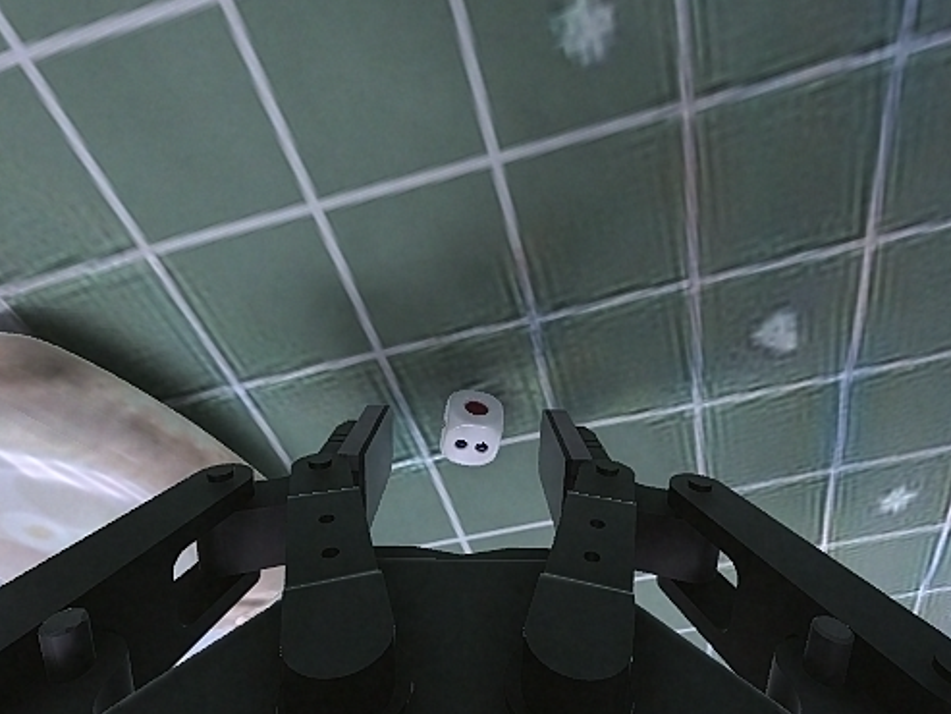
Hey, how wide's the small white die, in m? Round it. Number only.

0.02

Find the distance between the small white die and the camera. (Unit: m) Round it. Number only.

0.16

